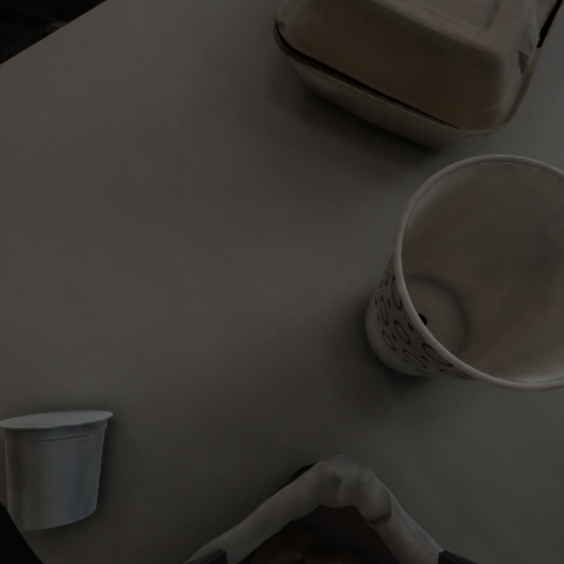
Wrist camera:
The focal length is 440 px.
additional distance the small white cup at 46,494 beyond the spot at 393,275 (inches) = 1.1
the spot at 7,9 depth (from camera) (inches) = 44.1
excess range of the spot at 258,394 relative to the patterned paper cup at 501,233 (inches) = 1.8
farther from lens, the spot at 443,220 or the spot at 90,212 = spot at 90,212
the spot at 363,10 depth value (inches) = 9.4
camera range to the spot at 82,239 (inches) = 10.8
